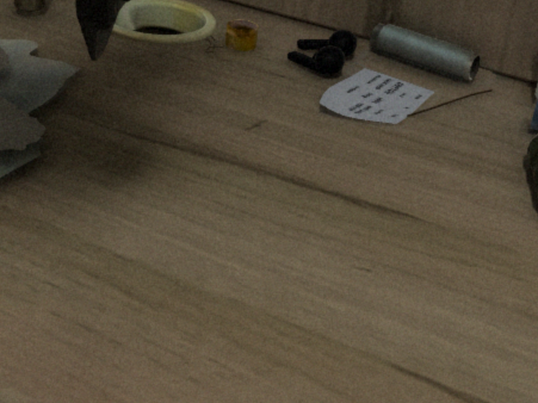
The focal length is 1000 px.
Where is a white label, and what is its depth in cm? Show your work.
Pixel: (383, 93)
Endpoints: (334, 85), (413, 111)
Apparent span = sqrt((413 - 334)^2 + (111 - 85)^2) = 83 px
Physical span ≈ 4.3 cm
Distance = focal length * physical span / apparent span = 1000 * 4.3 / 83 = 51.8 cm
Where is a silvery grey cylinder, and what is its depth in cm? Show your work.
Pixel: (426, 45)
Endpoints: (372, 33), (478, 69)
Apparent span = sqrt((478 - 372)^2 + (69 - 33)^2) = 112 px
Physical span ≈ 6.2 cm
Distance = focal length * physical span / apparent span = 1000 * 6.2 / 112 = 55.4 cm
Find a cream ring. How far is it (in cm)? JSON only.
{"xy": [185, 28], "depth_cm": 63.0}
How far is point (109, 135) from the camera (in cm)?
46.1
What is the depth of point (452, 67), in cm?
55.0
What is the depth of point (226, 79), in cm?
53.2
